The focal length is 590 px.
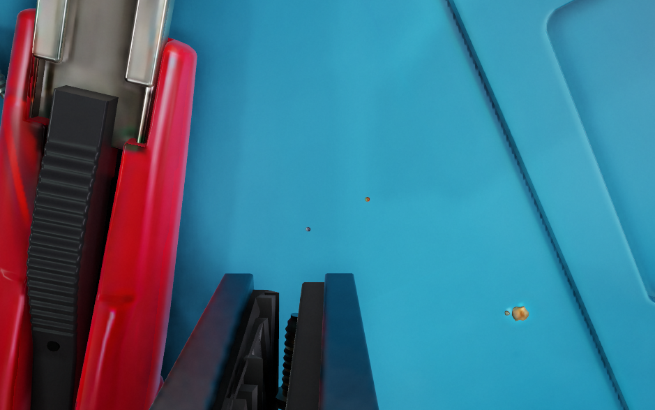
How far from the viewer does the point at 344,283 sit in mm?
76

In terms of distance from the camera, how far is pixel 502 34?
99 mm

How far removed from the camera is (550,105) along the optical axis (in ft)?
0.34

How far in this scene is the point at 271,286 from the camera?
4.58 inches

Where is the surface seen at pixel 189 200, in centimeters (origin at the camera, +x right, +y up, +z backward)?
(-2.6, 0.1, -11.1)

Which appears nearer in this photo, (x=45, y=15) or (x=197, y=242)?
(x=45, y=15)

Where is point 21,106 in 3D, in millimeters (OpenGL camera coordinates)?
(-46, 15, -90)

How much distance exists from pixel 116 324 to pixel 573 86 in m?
0.09

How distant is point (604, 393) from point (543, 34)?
0.247 ft

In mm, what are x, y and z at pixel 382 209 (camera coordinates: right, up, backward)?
(10, -1, -111)

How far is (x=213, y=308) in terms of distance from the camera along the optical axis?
0.07 meters

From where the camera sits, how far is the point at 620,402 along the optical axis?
4.84 inches

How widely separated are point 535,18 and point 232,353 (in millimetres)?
74

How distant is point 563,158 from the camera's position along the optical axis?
10.5cm

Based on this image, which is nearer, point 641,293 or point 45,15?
point 45,15

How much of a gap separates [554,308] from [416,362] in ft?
0.10

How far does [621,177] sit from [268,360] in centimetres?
7.6

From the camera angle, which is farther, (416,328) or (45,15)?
(416,328)

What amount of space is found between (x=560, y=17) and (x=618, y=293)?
2.10 inches

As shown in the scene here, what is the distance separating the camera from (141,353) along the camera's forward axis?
0.330ft

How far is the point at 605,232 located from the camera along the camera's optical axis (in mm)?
109
